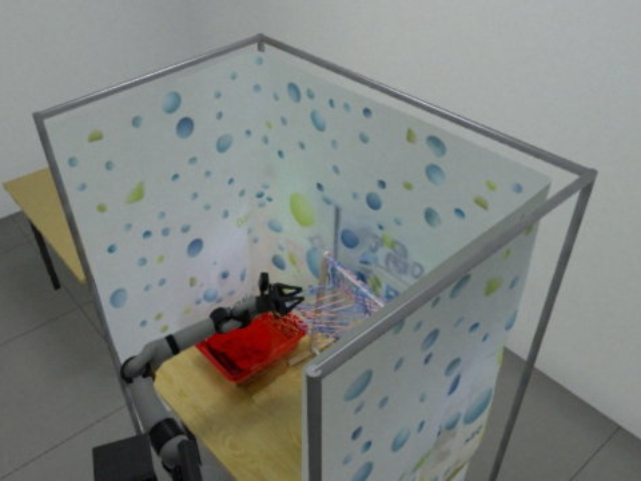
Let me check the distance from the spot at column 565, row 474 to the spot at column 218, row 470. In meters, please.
1.51 metres
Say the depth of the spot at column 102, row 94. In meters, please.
1.60 metres
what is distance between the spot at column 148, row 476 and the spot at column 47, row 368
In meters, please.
2.06 metres
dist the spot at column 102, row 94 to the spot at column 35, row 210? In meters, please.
1.58 metres
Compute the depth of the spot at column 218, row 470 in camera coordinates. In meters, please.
2.65 metres
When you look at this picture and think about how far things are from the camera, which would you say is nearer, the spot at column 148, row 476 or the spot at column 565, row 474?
The spot at column 148, row 476
